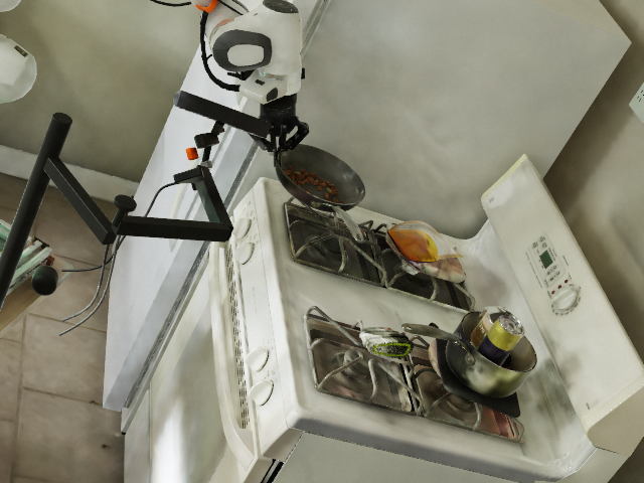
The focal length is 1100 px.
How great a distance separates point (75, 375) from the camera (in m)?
3.089

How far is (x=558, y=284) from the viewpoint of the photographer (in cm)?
225.5

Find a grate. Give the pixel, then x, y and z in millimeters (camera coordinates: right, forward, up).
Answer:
(467, 294), at (320, 2430, -116)

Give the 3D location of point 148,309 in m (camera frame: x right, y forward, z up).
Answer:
(-0.429, 2.731, -0.168)

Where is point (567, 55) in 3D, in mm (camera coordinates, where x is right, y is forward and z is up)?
(544, 2449, 412)

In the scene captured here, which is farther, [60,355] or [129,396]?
[60,355]

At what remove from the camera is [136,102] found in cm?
364.4

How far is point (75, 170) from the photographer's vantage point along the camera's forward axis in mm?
3747

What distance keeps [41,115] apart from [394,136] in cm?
154.9

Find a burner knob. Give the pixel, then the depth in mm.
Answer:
(246, 253), 2350 mm

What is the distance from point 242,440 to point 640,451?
2.741ft

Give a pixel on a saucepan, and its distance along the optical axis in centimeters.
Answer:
(507, 381), 207.5 centimeters

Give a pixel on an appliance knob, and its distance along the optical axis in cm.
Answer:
(560, 298), 220.3 cm

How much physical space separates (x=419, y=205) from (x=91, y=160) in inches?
59.55

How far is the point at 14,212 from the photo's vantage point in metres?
3.556

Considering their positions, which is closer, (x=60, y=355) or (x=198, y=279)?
(x=198, y=279)

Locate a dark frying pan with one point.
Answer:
(323, 160)

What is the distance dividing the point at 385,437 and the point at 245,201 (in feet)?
2.499

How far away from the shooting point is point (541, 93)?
249.8 centimetres

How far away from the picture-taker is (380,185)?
8.510 ft

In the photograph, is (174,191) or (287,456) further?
(174,191)

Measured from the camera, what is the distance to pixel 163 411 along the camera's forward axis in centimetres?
262.0
